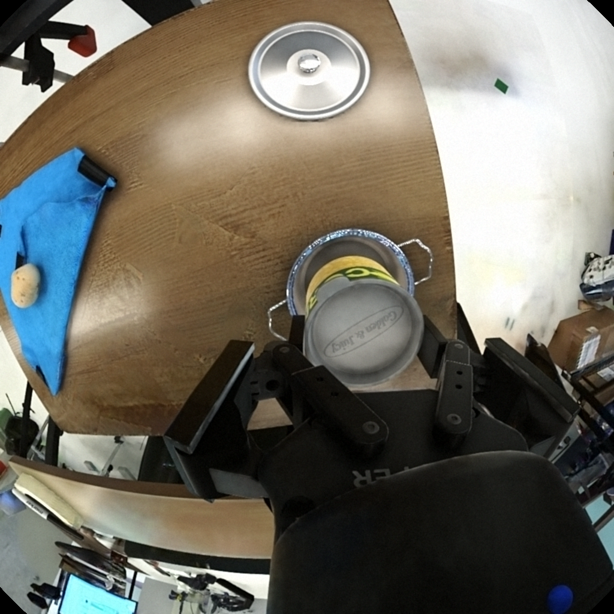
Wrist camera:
end effector tip to the beige potato at (27, 283) distance: 0.34 m
end effector tip to the silver pot lid at (312, 51) distance: 0.22 m
